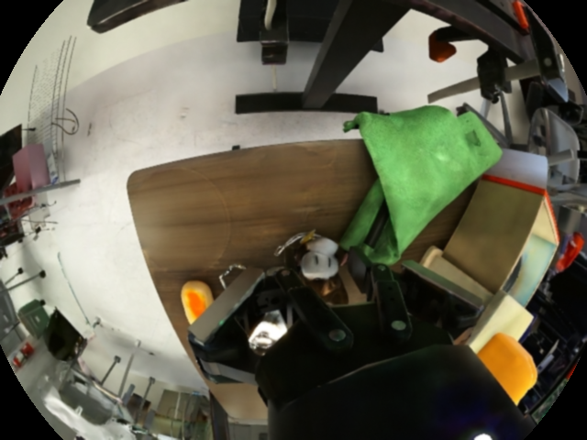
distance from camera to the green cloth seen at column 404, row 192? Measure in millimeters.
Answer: It's 156 millimeters away.
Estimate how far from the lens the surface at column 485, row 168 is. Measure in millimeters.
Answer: Approximately 169 millimeters.
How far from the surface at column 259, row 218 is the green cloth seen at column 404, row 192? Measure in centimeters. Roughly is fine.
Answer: My estimate is 12 centimeters.
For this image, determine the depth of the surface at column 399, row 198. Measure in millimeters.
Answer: Roughly 155 millimeters from the viewpoint.
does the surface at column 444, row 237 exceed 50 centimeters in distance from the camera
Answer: no
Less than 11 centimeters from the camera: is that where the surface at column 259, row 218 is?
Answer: no
